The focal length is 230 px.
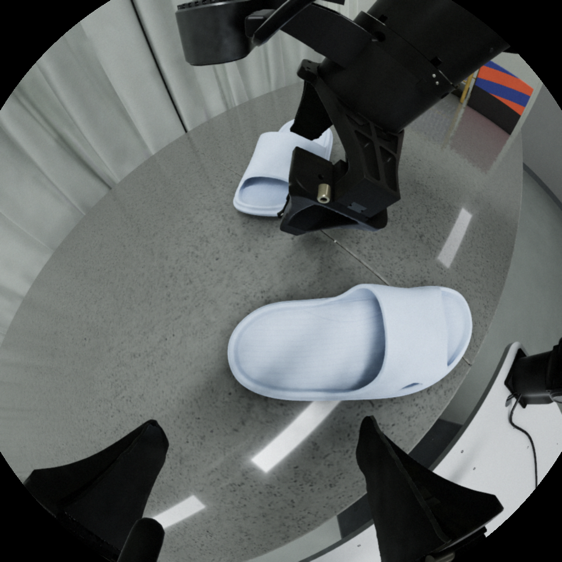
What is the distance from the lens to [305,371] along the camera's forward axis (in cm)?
17.9

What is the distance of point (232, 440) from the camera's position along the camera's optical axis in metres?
0.172

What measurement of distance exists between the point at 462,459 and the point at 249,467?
335 millimetres

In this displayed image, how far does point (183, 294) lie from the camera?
0.234m

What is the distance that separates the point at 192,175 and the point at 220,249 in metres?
0.161

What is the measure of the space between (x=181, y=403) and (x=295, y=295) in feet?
0.525

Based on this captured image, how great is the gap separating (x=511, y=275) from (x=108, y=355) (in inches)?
78.58

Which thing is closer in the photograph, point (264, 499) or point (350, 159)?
point (350, 159)

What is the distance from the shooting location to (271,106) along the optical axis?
386 mm

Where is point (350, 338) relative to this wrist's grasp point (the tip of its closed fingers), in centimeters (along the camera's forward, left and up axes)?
(10.1, -7.0, 2.2)

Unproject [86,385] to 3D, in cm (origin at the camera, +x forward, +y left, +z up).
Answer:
(20.0, 25.9, -13.9)

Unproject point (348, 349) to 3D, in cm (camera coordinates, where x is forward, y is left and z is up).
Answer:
(18.2, -5.8, -5.9)

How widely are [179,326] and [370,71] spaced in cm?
25.7

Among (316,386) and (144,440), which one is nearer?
(144,440)

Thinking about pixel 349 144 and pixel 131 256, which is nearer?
pixel 349 144

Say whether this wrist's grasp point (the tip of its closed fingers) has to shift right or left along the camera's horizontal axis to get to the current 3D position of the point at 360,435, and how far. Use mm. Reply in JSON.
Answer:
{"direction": "right", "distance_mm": 44}

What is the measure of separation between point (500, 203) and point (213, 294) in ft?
1.561

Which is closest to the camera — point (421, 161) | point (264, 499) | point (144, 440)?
point (144, 440)

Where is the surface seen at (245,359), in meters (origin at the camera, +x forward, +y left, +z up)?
(0.183, 0.030, -0.066)

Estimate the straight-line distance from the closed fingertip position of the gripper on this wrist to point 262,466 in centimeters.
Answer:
12.6

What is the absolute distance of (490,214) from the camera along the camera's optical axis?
237 mm

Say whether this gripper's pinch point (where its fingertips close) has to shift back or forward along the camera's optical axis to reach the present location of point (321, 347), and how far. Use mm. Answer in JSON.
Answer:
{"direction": "forward", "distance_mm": 100}

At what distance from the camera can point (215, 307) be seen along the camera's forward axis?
0.225m

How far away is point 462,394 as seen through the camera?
81.0 cm

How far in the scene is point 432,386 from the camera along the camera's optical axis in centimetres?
17.1

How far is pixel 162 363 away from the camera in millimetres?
207

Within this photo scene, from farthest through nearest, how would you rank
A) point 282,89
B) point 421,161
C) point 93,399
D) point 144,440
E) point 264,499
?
1. point 282,89
2. point 421,161
3. point 93,399
4. point 264,499
5. point 144,440
